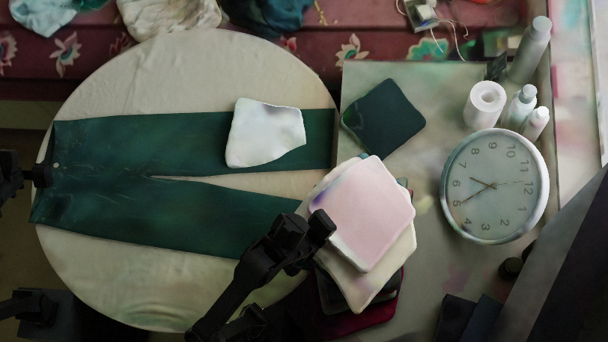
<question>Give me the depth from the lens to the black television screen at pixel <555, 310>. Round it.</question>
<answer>The black television screen at pixel <555, 310> has a depth from the camera of 1.1 m.</answer>
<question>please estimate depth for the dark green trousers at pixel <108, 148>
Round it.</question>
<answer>The photo places the dark green trousers at pixel <108, 148> at a depth of 2.0 m.</answer>
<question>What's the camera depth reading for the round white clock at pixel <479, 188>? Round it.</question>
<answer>Relative to the camera, the round white clock at pixel <479, 188> sits at a depth of 1.7 m.</answer>
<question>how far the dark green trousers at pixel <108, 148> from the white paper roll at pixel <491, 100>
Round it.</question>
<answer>The distance of the dark green trousers at pixel <108, 148> from the white paper roll at pixel <491, 100> is about 1.2 m.</answer>
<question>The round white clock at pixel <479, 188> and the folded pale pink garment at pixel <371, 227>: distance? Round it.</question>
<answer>The actual distance between the round white clock at pixel <479, 188> and the folded pale pink garment at pixel <371, 227> is close to 0.4 m.</answer>
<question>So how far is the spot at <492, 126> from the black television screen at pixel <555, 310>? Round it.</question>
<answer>The spot at <492, 126> and the black television screen at pixel <555, 310> sit about 0.9 m from each other.</answer>
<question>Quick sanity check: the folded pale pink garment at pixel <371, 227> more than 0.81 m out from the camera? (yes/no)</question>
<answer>Yes.</answer>
